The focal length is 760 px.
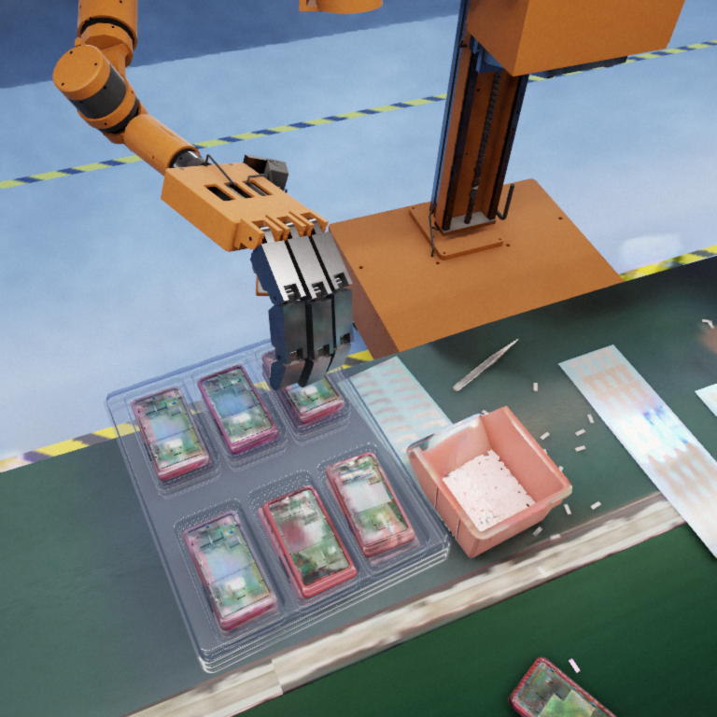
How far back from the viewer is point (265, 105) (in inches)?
106.79

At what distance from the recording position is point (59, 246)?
2.190m

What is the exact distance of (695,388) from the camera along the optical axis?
1053 millimetres

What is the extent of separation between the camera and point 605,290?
1.171m

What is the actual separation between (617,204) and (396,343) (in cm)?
123.2

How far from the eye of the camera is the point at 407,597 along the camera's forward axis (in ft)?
2.756

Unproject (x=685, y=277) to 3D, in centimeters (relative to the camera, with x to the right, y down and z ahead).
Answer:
(51.9, -12.8, 119.9)

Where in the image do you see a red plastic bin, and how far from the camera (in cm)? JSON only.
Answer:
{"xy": [446, 451], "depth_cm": 94.1}

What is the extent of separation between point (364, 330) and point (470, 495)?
0.888 metres

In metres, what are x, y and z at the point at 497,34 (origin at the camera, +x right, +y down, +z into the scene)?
(0.217, -0.507, 1.181)

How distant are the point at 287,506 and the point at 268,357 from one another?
0.224m

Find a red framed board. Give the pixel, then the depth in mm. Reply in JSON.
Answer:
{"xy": [354, 484], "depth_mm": 882}

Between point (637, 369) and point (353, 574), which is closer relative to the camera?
point (353, 574)

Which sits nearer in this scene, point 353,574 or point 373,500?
point 353,574

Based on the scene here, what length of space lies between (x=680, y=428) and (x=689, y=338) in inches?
6.93

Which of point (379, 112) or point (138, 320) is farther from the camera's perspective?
point (379, 112)

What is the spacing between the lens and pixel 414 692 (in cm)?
78.0

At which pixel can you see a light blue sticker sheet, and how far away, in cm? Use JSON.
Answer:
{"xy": [656, 433], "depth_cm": 99.7}

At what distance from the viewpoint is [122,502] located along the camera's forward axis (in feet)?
2.946

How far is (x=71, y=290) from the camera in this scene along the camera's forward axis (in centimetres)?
208.0
